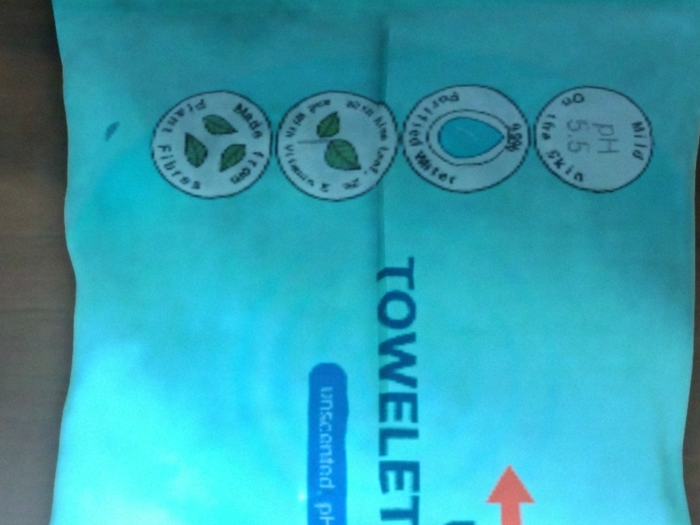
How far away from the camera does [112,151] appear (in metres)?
0.15

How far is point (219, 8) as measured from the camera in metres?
0.16

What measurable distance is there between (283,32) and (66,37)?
2.8 cm

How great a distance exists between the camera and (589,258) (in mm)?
143

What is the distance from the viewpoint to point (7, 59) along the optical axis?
172 millimetres

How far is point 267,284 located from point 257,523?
2.8cm

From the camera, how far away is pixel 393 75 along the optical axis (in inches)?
5.90

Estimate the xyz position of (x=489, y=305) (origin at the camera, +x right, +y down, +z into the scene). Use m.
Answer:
(0.016, 0.005, 0.141)

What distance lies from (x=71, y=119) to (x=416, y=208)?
0.04 m

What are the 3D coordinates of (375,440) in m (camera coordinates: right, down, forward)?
(0.003, 0.020, 0.137)

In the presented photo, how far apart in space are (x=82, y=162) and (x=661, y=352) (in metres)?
0.07

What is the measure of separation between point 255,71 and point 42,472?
62 millimetres

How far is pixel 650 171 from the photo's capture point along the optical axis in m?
0.15

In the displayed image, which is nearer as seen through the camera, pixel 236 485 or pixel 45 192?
pixel 236 485

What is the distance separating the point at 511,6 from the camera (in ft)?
0.52

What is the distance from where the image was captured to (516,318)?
14.1cm

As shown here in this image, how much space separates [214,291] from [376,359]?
0.02m

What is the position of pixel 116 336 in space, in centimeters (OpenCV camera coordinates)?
(-2.7, 0.9, 14.2)

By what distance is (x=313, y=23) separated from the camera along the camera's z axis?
0.16m

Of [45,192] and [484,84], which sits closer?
[484,84]
